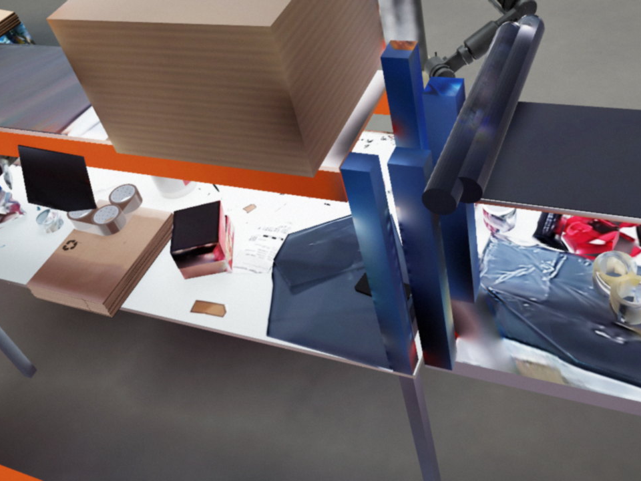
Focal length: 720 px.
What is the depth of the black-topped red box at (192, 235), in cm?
219.9
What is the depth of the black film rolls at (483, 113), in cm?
144.0
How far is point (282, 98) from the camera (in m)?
1.23
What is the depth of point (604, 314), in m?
1.81
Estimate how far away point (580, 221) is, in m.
2.00
